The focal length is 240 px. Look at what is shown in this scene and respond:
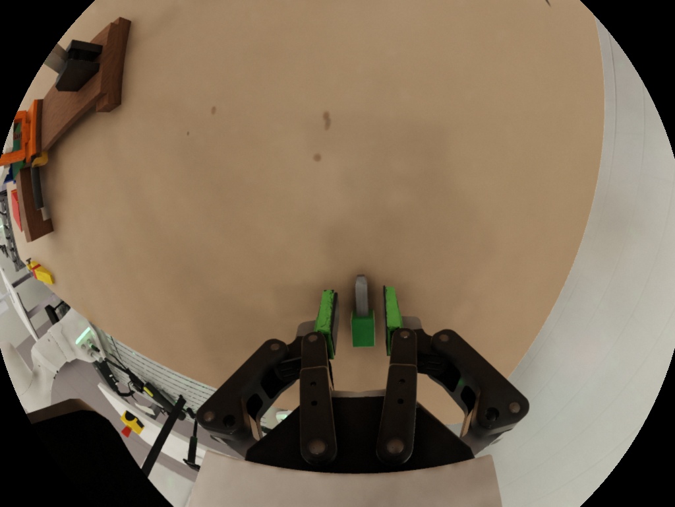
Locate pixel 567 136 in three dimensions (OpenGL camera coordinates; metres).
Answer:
(0.171, 0.087, -0.105)

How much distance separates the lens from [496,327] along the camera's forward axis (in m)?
0.169

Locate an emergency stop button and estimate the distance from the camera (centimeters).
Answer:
(135, 426), 52.8 centimeters

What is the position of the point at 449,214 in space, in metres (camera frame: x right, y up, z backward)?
(0.071, 0.024, -0.140)

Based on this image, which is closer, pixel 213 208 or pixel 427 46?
pixel 427 46

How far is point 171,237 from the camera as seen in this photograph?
16.6 cm

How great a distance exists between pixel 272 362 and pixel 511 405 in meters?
0.104

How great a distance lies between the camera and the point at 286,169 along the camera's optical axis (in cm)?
14.0

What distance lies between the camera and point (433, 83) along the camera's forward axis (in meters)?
0.111

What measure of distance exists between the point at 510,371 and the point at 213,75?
37.1 cm

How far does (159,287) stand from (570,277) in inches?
64.03

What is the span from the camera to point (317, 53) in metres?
0.110

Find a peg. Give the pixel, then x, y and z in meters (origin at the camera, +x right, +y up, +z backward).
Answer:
[362, 319], at (0.017, -0.044, -0.157)

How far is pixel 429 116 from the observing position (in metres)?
0.119

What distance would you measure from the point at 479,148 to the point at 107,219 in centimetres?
32.9

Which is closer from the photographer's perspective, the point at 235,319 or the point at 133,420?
the point at 235,319

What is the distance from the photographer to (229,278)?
173 mm

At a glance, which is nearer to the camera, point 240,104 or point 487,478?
point 487,478

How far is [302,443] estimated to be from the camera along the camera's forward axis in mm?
62
